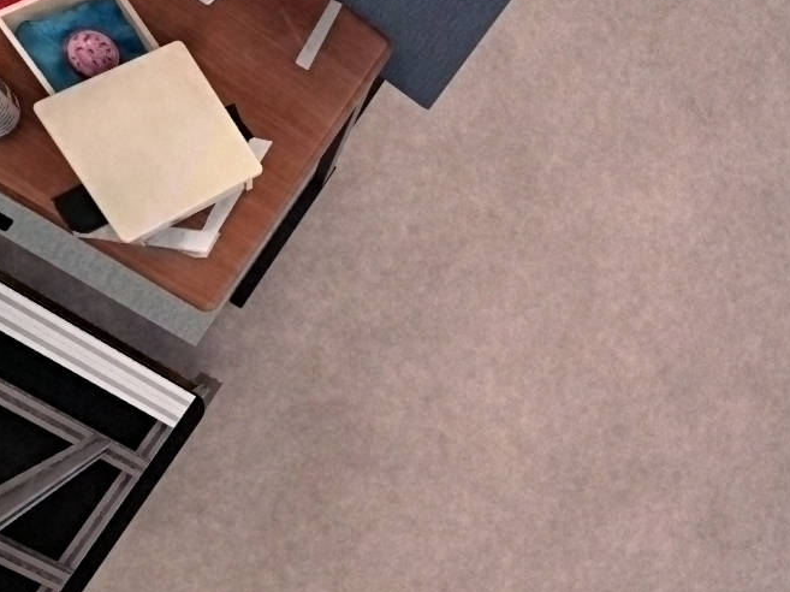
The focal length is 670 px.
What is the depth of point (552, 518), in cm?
158.2
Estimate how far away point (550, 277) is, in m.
1.605
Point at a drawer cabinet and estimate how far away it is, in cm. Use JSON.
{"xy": [108, 122], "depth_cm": 63.1}
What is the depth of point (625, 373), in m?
1.660
